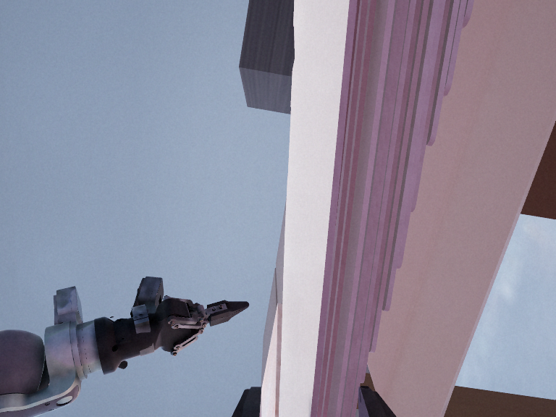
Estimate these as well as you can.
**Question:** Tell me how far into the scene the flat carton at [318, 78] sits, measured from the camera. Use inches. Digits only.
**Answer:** 4.3

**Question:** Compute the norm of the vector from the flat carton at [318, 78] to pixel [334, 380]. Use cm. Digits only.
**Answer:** 8.6

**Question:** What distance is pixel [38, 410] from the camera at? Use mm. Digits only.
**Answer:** 408

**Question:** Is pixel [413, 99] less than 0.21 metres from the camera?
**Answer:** yep

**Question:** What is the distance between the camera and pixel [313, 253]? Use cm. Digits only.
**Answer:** 9.1

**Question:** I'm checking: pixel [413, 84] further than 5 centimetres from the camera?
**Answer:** yep

